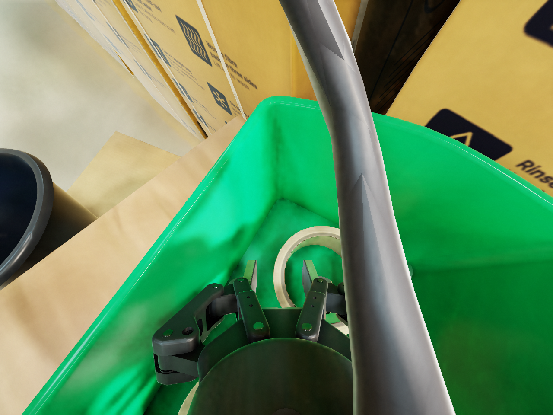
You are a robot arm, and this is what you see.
Checking: how far is the yellowish tape roll at pixel column 304, row 237 from point column 509, row 12? (Unit: cm) Return JSON.
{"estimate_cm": 19.3}
Along the viewing direction, how far away is the yellowish tape roll at pixel column 304, row 237? (Unit: cm) Return JSON.
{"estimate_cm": 20.6}
So how far is point column 450, row 350 from point column 252, row 53? (Unit: cm) Return JSON.
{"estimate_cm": 34.0}
I want to know how far point column 450, row 350 is from the camera. (Unit: cm) Return JSON.
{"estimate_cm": 15.8}
Need depth of point column 252, row 53 from the camera. (Unit: cm) Return JSON.
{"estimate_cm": 24.2}
Distance, point column 45, row 346 to point column 491, row 299? (Unit: cm) Return JSON.
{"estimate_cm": 41.7}
How far away does point column 491, row 299 sit from the point where this was shot? (Unit: cm) Return JSON.
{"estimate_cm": 15.1}
Measure point column 314, row 335 to point column 507, row 160, straight line. (Unit: cm) Return JSON.
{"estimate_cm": 20.0}
